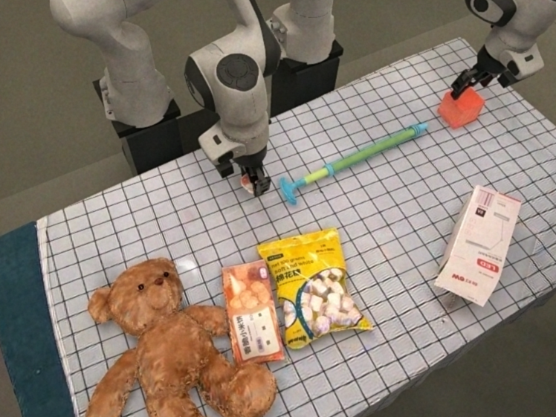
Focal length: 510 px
the white light bulb box located at x=478, y=253 depth (from camera) = 104.7 centimeters
estimated depth of the orange red cube located at x=469, y=104 = 128.9 centimeters
the spot at x=112, y=23 distance to camera = 102.4 centimeters
